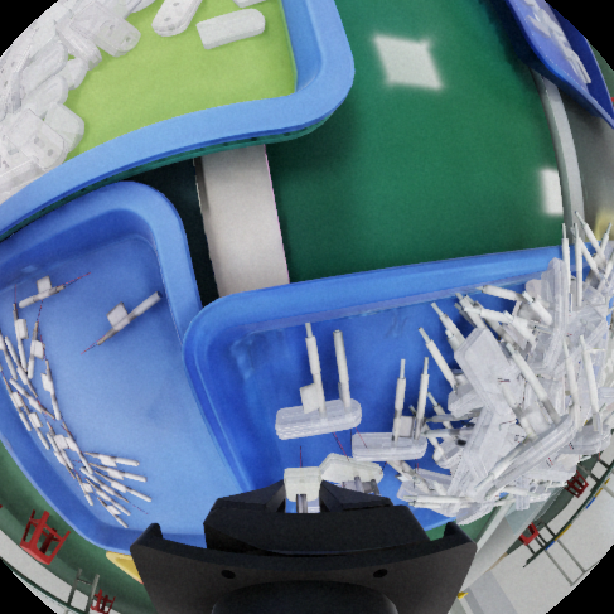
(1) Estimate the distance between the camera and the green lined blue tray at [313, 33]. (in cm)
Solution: 7.6 centimeters
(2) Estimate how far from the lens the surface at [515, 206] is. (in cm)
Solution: 17.7 centimeters
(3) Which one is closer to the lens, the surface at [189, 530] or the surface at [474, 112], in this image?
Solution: The surface at [474, 112]
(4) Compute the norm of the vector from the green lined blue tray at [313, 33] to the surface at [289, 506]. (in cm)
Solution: 29.7 centimeters
